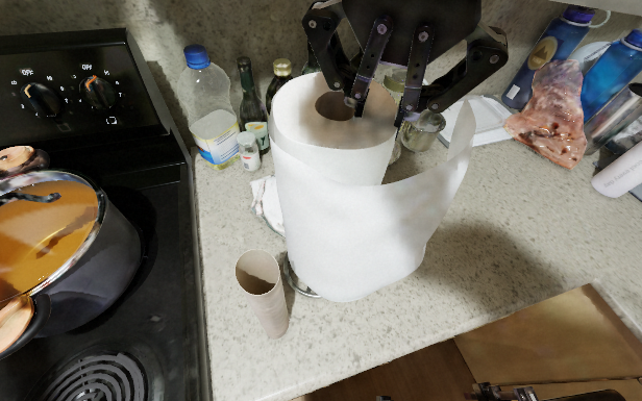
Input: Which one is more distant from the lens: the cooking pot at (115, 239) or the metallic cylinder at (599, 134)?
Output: The metallic cylinder, I'd say.
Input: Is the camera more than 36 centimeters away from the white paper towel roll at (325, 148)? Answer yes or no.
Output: no
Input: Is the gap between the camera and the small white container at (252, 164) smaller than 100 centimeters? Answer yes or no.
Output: yes
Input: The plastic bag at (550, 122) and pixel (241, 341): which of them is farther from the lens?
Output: the plastic bag at (550, 122)
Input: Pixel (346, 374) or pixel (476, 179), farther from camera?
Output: Looks like pixel (476, 179).
